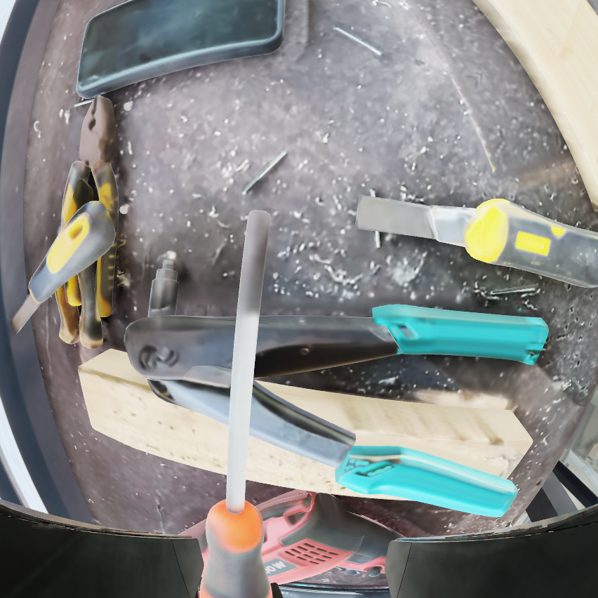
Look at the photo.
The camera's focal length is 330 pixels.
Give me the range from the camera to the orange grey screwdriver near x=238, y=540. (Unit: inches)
3.2 in
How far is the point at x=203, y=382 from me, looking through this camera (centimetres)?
17.7 cm
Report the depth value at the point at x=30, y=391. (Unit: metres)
0.251 m
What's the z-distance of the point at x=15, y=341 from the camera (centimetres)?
23.5 cm
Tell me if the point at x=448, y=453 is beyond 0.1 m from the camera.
yep
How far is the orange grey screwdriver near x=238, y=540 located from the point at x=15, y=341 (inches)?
11.7 in
